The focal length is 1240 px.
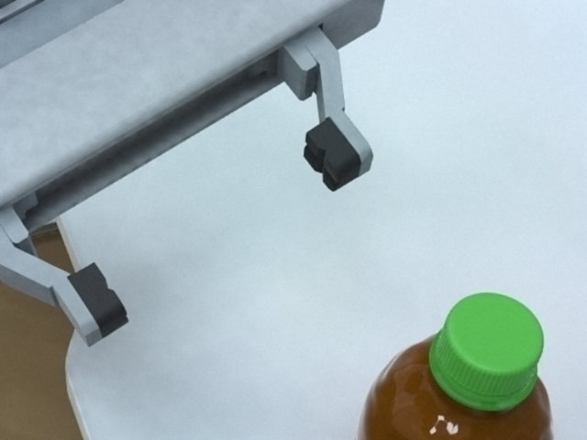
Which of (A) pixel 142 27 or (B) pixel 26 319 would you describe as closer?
(A) pixel 142 27

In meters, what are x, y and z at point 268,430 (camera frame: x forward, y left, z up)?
(0.577, 0.012, -0.098)

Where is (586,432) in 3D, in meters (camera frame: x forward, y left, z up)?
(0.593, -0.141, -0.102)

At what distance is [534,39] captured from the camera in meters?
0.772

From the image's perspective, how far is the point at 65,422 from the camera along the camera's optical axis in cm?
139.9

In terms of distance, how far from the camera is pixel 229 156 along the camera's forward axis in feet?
2.248

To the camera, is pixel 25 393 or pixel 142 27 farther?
pixel 25 393

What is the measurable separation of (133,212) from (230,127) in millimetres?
82

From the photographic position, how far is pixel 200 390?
0.588 metres

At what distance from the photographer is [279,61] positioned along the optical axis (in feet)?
1.360

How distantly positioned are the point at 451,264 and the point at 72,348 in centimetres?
20.1

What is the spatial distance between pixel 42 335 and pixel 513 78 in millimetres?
870

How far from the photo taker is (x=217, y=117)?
0.416 meters

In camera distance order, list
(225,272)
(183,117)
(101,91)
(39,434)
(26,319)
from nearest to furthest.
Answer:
(101,91) < (183,117) < (225,272) < (39,434) < (26,319)

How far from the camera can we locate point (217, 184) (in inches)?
26.42

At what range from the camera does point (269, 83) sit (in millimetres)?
422

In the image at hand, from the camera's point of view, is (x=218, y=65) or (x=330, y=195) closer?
(x=218, y=65)

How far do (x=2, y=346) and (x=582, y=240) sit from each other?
940 mm

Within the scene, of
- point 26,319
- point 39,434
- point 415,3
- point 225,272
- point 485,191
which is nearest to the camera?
point 225,272

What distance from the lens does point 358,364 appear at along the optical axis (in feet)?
1.987

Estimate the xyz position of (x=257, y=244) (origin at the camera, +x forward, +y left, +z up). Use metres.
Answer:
(0.647, 0.019, -0.013)

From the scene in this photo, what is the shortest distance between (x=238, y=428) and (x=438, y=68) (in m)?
0.279

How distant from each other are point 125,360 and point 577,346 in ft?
0.743
